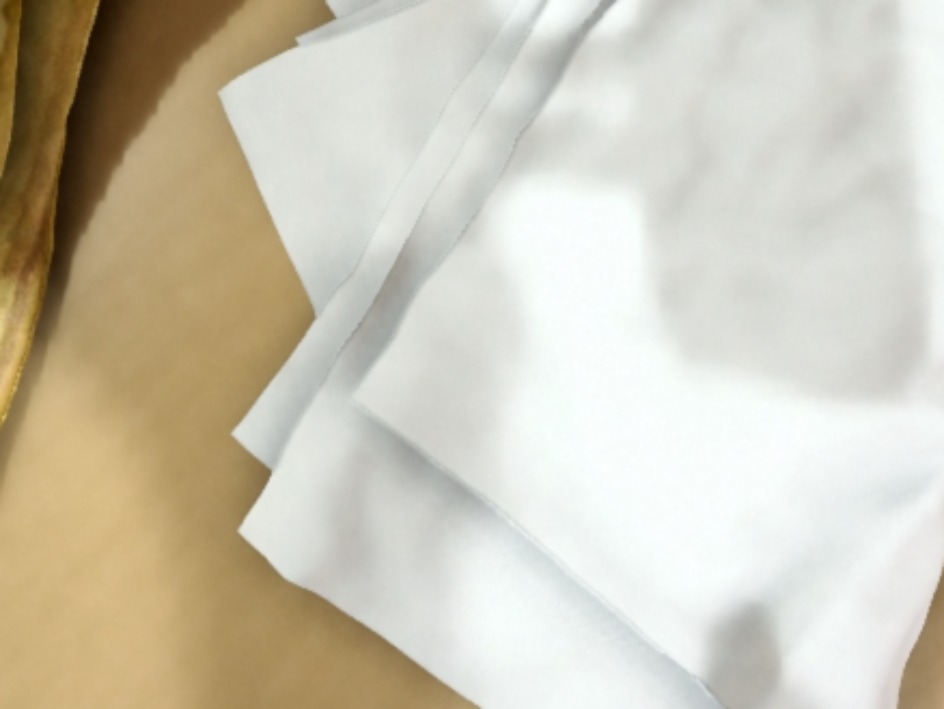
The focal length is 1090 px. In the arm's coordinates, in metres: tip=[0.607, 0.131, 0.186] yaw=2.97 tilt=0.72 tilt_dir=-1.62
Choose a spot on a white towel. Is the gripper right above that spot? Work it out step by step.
White towel: at (662, 214)
Going straight down, the gripper lands at: (518, 421)
Gap right in the image ~ 0.029 m
Gap up in the image ~ 0.040 m
Image right, in the arm's axes = (cos(yaw), sin(yaw)) = (cos(2.97), sin(2.97)) = (-0.985, 0.171)
Image up, in the arm's axes = (-sin(yaw), cos(yaw)) = (-0.171, -0.985)
Move = gap right * image right + gap up * image up = 0.029 * (-0.985, 0.171) + 0.040 * (-0.171, -0.985) = (-0.035, -0.034) m
Target = tip + move = (0.607, 0.131) + (-0.035, -0.034) = (0.572, 0.097) m
Distance to move = sqrt((-0.035)**2 + (-0.034)**2) = 0.049 m
Lined up (within 0.02 m)? 0.049 >= 0.02, so no
